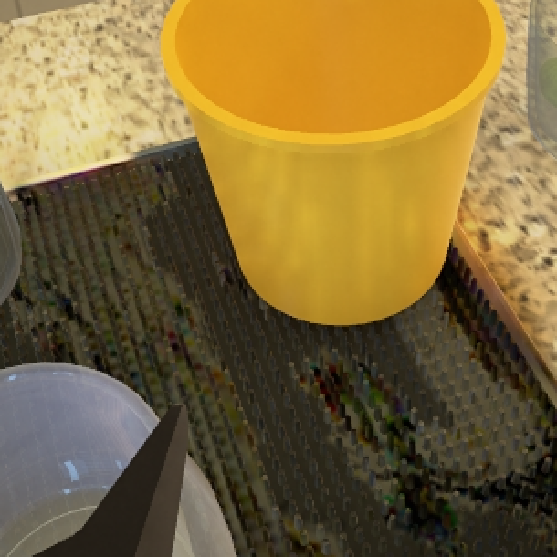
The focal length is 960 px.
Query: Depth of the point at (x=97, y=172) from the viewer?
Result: 46.9cm
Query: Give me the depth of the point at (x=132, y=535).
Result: 11.0cm
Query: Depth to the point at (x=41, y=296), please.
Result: 42.5cm
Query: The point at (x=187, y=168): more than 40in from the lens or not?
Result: Nope
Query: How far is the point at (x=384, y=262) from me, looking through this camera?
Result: 36.0cm
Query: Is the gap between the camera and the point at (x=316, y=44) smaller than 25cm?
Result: Nope
